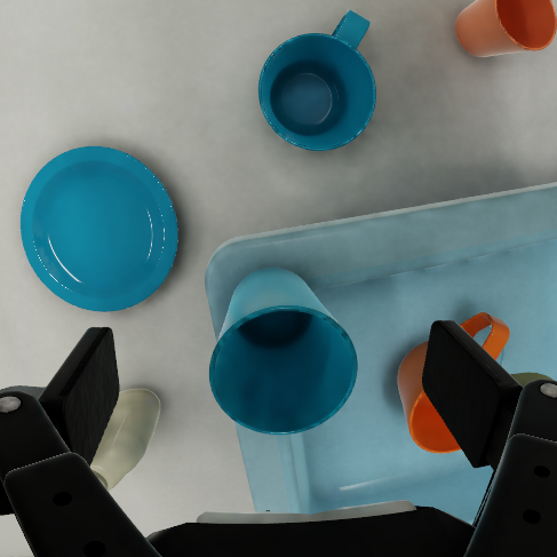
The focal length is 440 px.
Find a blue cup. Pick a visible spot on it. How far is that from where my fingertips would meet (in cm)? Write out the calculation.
Where the fingertips would meet: pixel (272, 338), depth ≈ 12.5 cm
Blue cup: pixel (267, 373), depth ≈ 15.0 cm
Forward = object depth - fingertip depth = 15.0 - 12.5 = 2.5 cm
Right of the fingertips ≈ 0.0 cm
Down from the fingertips ≈ 1.9 cm
Total distance = √(forward² + right² + down²) = √(2.5² + 0.0² + 1.9²) = 3.1 cm
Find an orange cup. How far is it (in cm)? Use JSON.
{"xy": [519, 15], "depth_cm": 19.8}
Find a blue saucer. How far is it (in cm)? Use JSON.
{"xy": [81, 225], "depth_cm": 25.0}
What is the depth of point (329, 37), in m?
0.189
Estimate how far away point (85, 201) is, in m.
0.247
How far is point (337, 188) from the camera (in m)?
0.248
